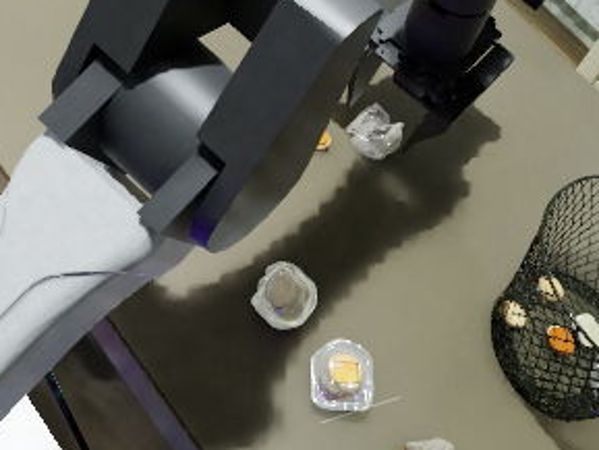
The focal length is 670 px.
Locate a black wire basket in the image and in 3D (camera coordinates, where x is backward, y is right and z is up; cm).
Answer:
(535, 399), at (-50.2, 18.0, -13.2)

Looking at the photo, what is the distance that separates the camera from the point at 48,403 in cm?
129.7

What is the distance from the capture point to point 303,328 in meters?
0.48

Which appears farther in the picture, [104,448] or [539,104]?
[104,448]

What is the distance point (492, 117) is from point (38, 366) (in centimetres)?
53.3

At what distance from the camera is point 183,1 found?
0.811 ft

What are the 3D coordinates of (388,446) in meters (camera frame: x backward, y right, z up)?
(-0.447, 0.060, -0.146)

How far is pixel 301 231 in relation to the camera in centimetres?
52.4

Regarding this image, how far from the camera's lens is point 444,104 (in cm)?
50.5

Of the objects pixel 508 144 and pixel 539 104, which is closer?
pixel 508 144

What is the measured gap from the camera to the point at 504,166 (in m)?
0.65

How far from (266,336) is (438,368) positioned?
13.1 centimetres

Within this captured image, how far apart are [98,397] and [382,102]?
3.055 feet

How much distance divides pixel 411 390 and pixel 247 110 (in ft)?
0.99

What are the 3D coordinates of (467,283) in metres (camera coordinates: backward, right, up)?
(-0.549, 0.140, -0.048)

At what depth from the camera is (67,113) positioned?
264mm

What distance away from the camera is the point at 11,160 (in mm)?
479

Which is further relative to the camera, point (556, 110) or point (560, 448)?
point (556, 110)
